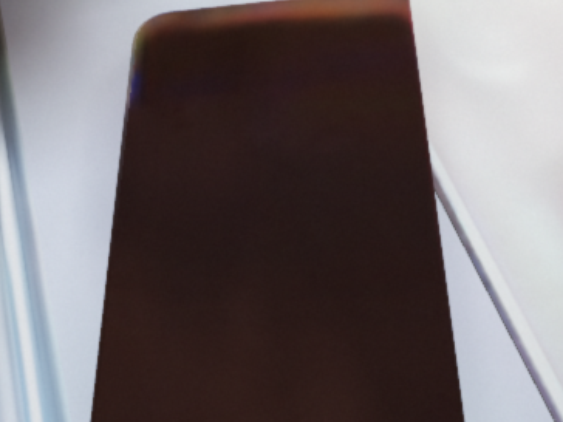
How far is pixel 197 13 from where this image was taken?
0.171 metres

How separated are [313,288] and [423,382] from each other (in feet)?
0.097

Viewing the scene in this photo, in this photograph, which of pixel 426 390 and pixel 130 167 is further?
pixel 130 167

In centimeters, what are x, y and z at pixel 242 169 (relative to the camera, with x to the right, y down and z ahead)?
(-1.0, -1.0, 14.9)

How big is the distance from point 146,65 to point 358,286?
0.082m

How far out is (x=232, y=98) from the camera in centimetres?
15.8

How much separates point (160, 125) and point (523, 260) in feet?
0.310

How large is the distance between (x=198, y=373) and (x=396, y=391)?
4.1 centimetres

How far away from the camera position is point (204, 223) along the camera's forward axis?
14.2 centimetres

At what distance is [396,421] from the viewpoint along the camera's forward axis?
0.124m

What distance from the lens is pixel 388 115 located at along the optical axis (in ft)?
0.515

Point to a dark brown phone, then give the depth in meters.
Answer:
(330, 367), 0.129 meters

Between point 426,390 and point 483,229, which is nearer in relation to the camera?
point 426,390

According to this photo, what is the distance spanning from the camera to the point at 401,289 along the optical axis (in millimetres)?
137

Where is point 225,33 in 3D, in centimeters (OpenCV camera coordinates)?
(-1.6, -5.0, 16.8)

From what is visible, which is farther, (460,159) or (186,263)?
(460,159)

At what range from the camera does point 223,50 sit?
0.543ft

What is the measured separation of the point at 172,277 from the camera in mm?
136
